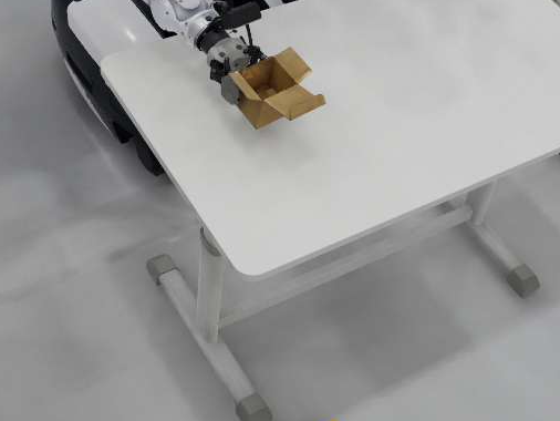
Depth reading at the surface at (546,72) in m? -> 2.16
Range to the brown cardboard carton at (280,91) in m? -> 1.96
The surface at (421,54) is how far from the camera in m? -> 2.16
